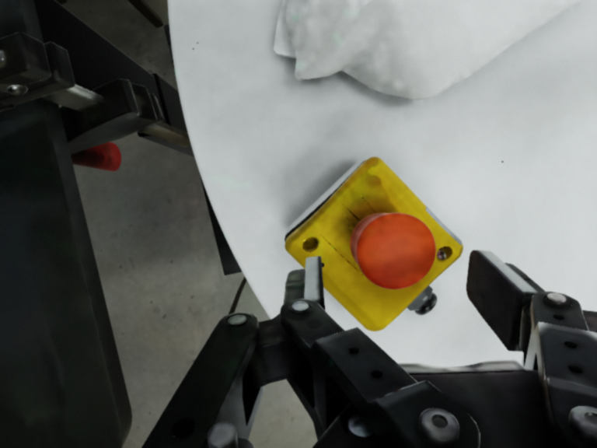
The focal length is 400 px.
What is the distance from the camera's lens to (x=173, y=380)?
3.344ft

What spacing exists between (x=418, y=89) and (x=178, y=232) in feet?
2.827

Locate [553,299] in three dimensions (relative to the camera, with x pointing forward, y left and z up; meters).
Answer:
(0.116, -0.074, -0.022)

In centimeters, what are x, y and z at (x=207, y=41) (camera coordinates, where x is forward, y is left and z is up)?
(28.5, 6.5, 13.0)

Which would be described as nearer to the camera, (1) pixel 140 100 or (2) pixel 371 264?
(2) pixel 371 264

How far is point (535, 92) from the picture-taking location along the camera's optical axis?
0.903 ft

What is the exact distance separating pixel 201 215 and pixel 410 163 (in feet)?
2.595

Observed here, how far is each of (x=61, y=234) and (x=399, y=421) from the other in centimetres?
20.8

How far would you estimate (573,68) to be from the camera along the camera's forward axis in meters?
0.274

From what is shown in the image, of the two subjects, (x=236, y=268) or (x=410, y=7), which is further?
(x=236, y=268)

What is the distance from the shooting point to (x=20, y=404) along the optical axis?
8.72 inches

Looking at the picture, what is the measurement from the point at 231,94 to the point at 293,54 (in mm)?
52

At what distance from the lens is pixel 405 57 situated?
0.229m

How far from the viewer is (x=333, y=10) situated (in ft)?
0.729

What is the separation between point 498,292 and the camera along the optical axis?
0.137m

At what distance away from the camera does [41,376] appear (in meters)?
0.220

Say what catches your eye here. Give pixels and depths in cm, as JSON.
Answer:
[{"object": "emergency stop button", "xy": [357, 253], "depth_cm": 18.9}]

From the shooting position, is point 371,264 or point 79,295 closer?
point 371,264
